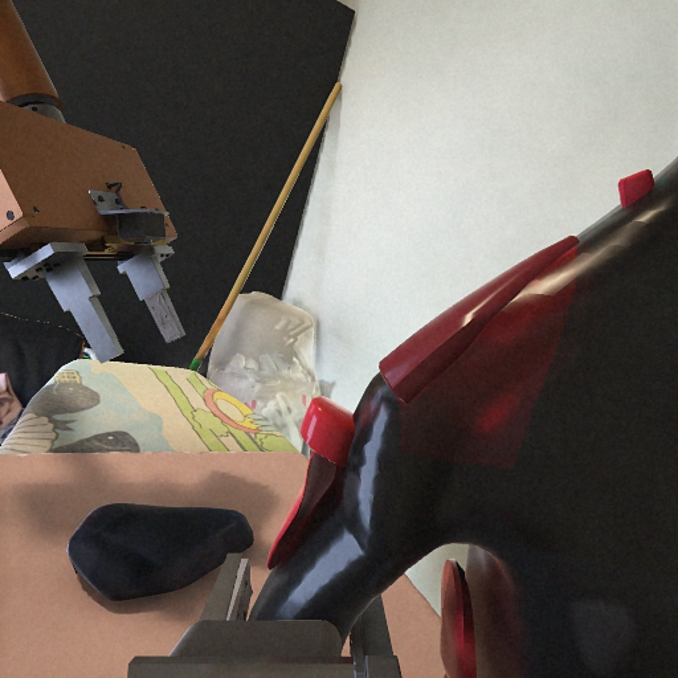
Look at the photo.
**Question:** The small dark navy cloth located at (174, 543) left of the gripper?
**Answer:** yep

**Question:** gripper pushed 10 cm where it points... still short of the small dark navy cloth located at (174, 543)?
**Answer:** yep

